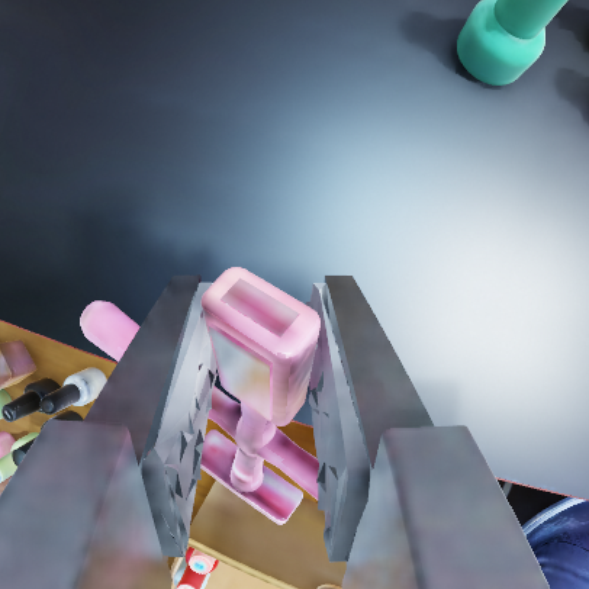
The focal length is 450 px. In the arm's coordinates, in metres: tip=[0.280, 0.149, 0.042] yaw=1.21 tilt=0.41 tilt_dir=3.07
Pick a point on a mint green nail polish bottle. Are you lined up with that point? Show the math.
Mint green nail polish bottle: at (512, 54)
Where the gripper would land: (300, 289)
Gap right in the picture ≈ 0.082 m
Gap up in the picture ≈ 0.093 m
Picture right, in the arm's axes = (cos(yaw), sin(yaw)) = (cos(1.21), sin(1.21)) = (0.353, 0.936)
Picture up, in the arm's axes = (-sin(yaw), cos(yaw)) = (-0.936, 0.353)
Move = gap right × picture right + gap up × picture up = 0.082 × (0.353, 0.936) + 0.093 × (-0.936, 0.353) = (-0.058, 0.110) m
Target = tip + move = (0.280, 0.149) + (-0.058, 0.110) = (0.222, 0.259) m
Length of the move = √((-0.058)² + 0.110²) = 0.124 m
Lined up (within 0.02 m)? 0.124 ≥ 0.02, so no
